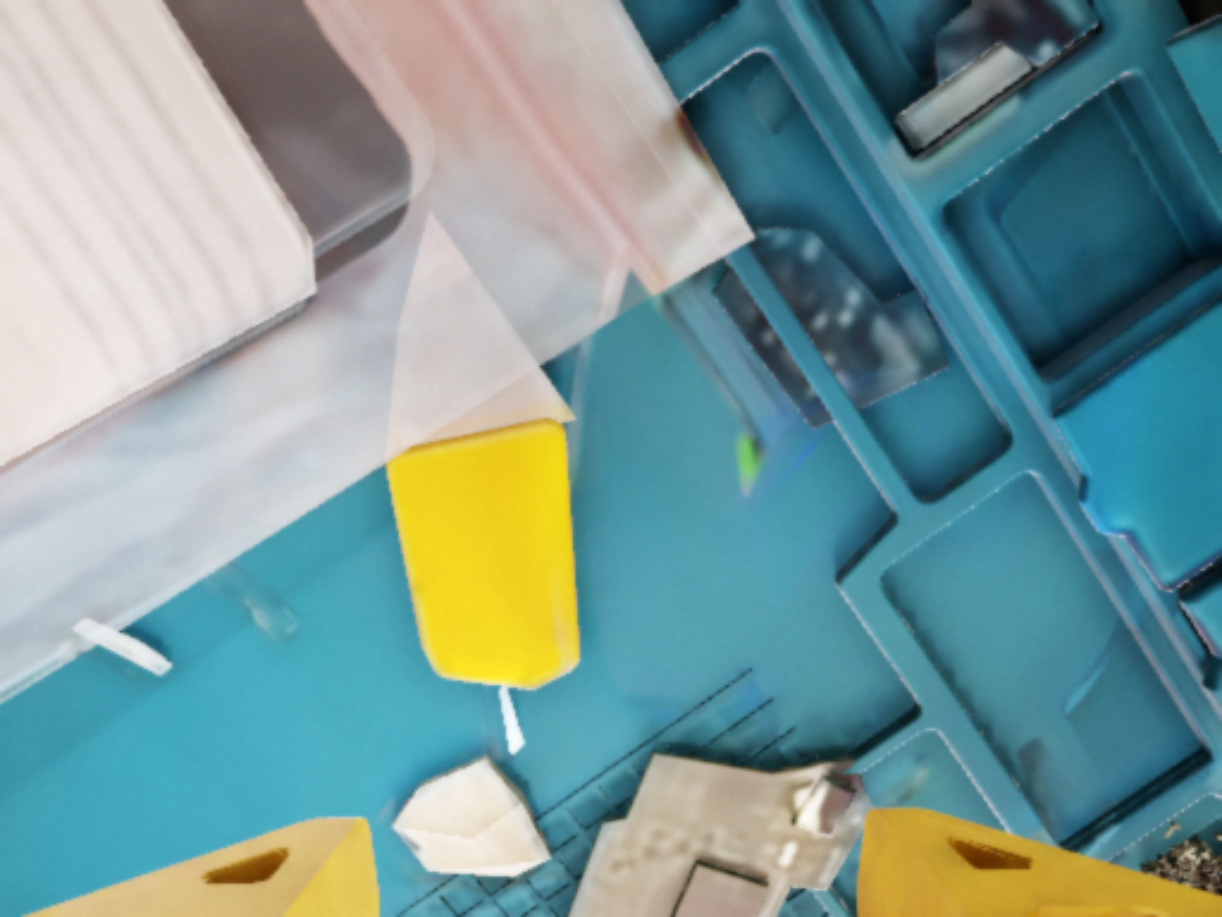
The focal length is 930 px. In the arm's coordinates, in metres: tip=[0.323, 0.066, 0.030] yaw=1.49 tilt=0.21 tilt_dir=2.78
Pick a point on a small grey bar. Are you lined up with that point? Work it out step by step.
Small grey bar: at (1001, 68)
Where the gripper would land: (587, 618)
Error right in the picture ≈ 0.064 m
Error up in the picture ≈ 0.086 m
Picture right, in the arm's axes = (cos(yaw), sin(yaw)) = (cos(1.49), sin(1.49)) = (0.081, 0.997)
Picture up, in the arm's axes = (-sin(yaw), cos(yaw)) = (-0.997, 0.081)
Move = error right × picture right + error up × picture up = 0.064 × (0.081, 0.997) + 0.086 × (-0.997, 0.081) = (-0.081, 0.071) m
New position = tip + move = (0.323, 0.066) + (-0.081, 0.071) = (0.242, 0.137) m
Length of the move = √((-0.081)² + 0.071²) = 0.108 m
Lined up (within 0.02 m)? 0.108 ≥ 0.02, so no
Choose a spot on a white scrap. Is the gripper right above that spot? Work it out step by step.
White scrap: at (495, 829)
Where the gripper would land: (587, 618)
Error right in the picture ≈ -0.016 m
Error up in the picture ≈ -0.035 m
Picture right, in the arm's axes = (cos(yaw), sin(yaw)) = (cos(1.49), sin(1.49)) = (0.081, 0.997)
Picture up, in the arm's axes = (-sin(yaw), cos(yaw)) = (-0.997, 0.081)
Move = error right × picture right + error up × picture up = -0.016 × (0.081, 0.997) + (-0.035) × (-0.997, 0.081) = (0.034, -0.019) m
New position = tip + move = (0.323, 0.066) + (0.034, -0.019) = (0.357, 0.047) m
Length of the move = √(0.034² + (-0.019)²) = 0.039 m
Lined up (within 0.02 m)? 0.039 ≥ 0.02, so no
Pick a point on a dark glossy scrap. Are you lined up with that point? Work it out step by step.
Dark glossy scrap: at (1041, 25)
Where the gripper would land: (587, 618)
Error right in the picture ≈ 0.069 m
Error up in the picture ≈ 0.092 m
Picture right, in the arm's axes = (cos(yaw), sin(yaw)) = (cos(1.49), sin(1.49)) = (0.081, 0.997)
Picture up, in the arm's axes = (-sin(yaw), cos(yaw)) = (-0.997, 0.081)
Move = error right × picture right + error up × picture up = 0.069 × (0.081, 0.997) + 0.092 × (-0.997, 0.081) = (-0.086, 0.076) m
New position = tip + move = (0.323, 0.066) + (-0.086, 0.076) = (0.237, 0.142) m
Length of the move = √((-0.086)² + 0.076²) = 0.115 m
Lined up (within 0.02 m)? 0.115 ≥ 0.02, so no
